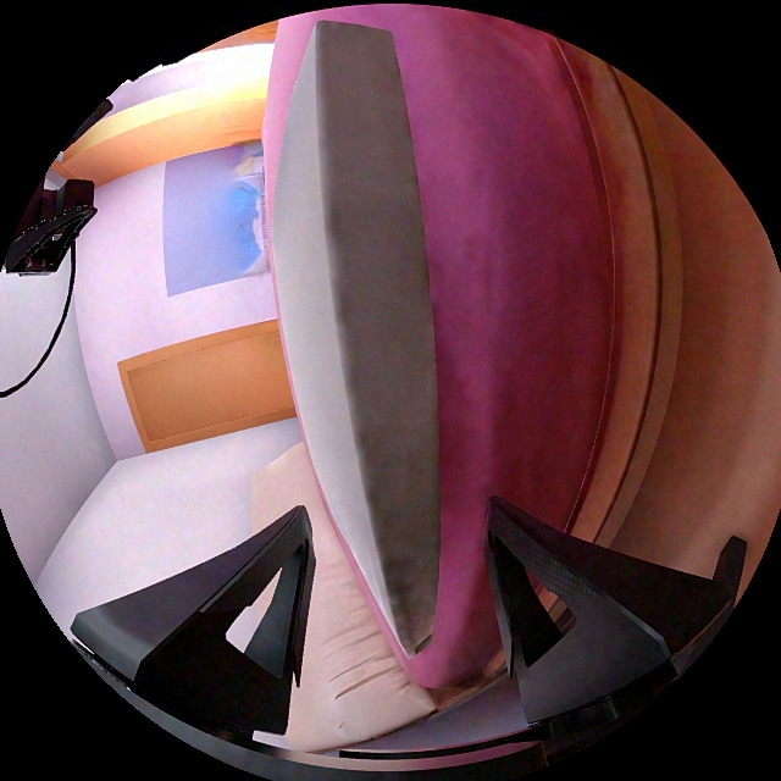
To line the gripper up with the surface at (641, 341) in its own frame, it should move 16 centimetres right and 6 centimetres up.
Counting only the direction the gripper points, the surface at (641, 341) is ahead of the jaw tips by 6 centimetres.
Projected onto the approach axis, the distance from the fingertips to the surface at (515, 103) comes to 6 centimetres.
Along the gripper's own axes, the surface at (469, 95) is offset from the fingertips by 3 centimetres right, 17 centimetres up and 4 centimetres forward.
